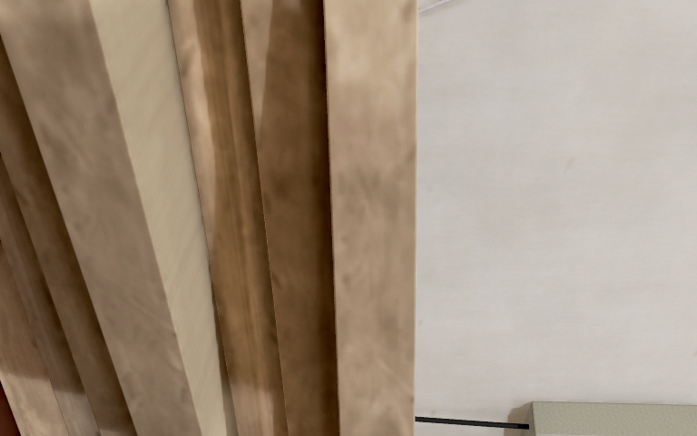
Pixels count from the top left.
Say the depth of the spot at [380, 333]. Measure in mm.
Answer: 150
how far is it the spot at [560, 116] to the spot at [380, 333]
Measure in mm.
Answer: 930
Determine whether the spot at [387, 62] is positioned at a distance of less than 200 mm from the camera. Yes or no?
Answer: yes
Guess how far the spot at [375, 294] is from the lens. Measure in mm.
Answer: 147
What's the camera's distance to the spot at [150, 257]? Measure in mm.
Answer: 141
What distance separates the spot at [560, 116] from the camera? Measure in mm.
Answer: 1017
Could you estimate how far the spot at [446, 394] is from the camera? Measure in mm.
Answer: 1769
